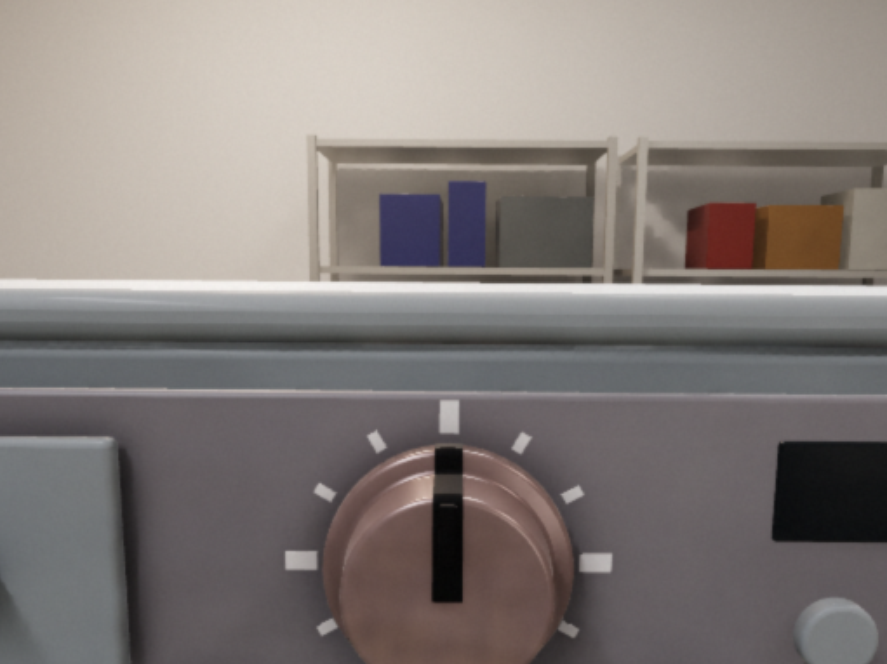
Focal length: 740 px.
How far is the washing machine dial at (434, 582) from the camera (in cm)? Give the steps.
Physical size ≈ 4.6 cm
Opposite edges: (360, 656), (537, 480)
Apparent size = √((537 - 360)² + (656 - 480)²) = 250 px
Distance from the camera = focal length × physical size / apparent size = 740 × 4.6 / 250 = 13.6 cm
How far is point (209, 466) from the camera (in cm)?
14.8
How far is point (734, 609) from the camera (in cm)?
15.2
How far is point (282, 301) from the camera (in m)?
0.144
